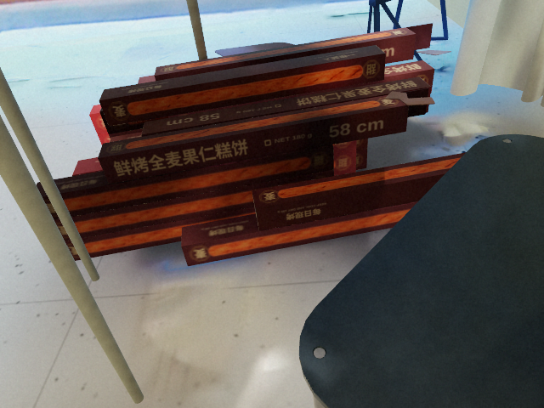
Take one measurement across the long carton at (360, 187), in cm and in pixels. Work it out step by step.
Physical size ≈ 8.0 cm
Edge pixels: (358, 171), (365, 210)
Size in pixels = sqrt((365 - 358)^2 + (210 - 171)^2) = 40 px
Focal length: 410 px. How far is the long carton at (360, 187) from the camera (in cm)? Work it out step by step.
Distance from the camera = focal length * physical size / size in pixels = 410 * 8.0 / 40 = 82.0 cm
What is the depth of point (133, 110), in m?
0.848
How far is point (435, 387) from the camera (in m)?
0.343
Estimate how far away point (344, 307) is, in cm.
41.6
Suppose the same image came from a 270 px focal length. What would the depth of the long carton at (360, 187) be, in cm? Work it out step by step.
Distance from the camera = focal length * physical size / size in pixels = 270 * 8.0 / 40 = 54.0 cm
